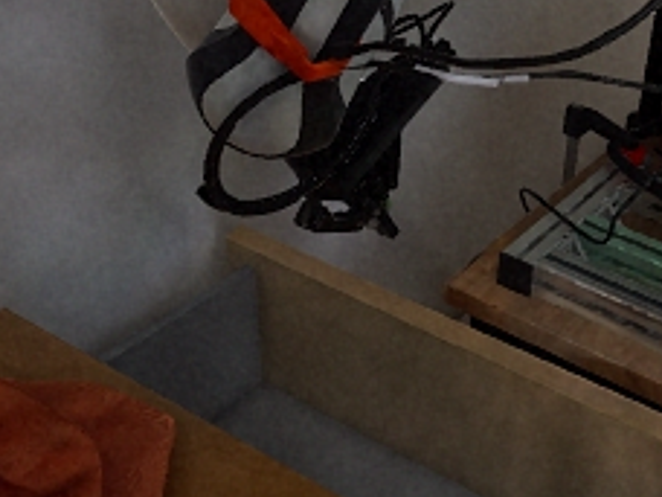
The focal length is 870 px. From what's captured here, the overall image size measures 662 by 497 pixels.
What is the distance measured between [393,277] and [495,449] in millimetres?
588

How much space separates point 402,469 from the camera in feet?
3.05

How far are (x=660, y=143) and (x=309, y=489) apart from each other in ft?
2.27

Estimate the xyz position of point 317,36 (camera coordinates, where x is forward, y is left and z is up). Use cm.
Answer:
(49.4, 0.6, 11.9)

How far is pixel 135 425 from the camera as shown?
657 mm

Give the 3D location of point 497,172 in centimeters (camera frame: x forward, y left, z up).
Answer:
(157.0, -30.5, 13.6)

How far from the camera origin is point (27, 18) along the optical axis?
0.79m

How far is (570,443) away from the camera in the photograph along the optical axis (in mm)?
776

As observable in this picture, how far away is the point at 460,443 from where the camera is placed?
0.88 m

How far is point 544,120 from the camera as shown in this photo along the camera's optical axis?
5.406 feet

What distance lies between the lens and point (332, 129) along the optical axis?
0.56m

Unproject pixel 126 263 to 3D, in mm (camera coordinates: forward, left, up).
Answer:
(976, 196, -11)

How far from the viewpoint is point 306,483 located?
62.9cm

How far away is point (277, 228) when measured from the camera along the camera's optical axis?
114.0cm
